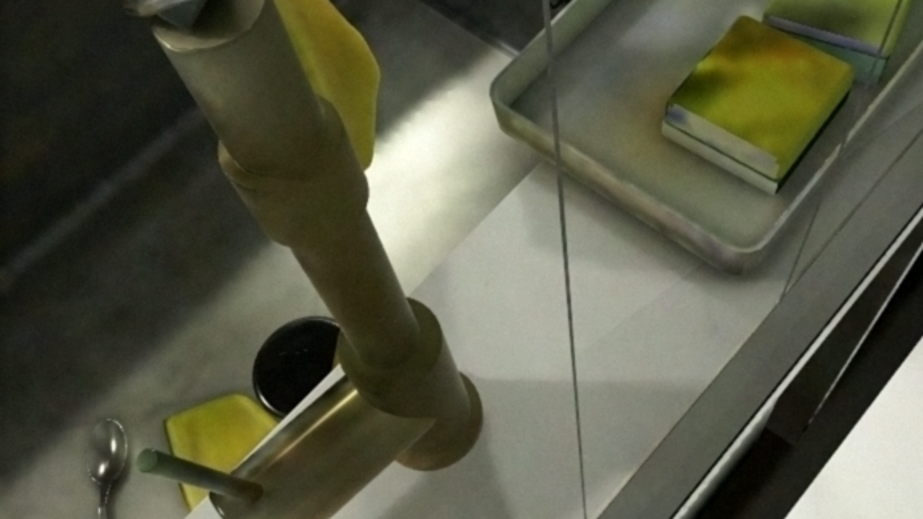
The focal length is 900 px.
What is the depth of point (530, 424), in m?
0.42
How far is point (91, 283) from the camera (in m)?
0.76
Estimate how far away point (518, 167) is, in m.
0.78
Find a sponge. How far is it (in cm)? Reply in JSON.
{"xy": [763, 120], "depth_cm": 44.8}
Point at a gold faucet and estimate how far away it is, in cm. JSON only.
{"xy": [382, 395], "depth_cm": 34.4}
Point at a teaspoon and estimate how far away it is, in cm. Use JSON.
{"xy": [103, 464], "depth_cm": 68.7}
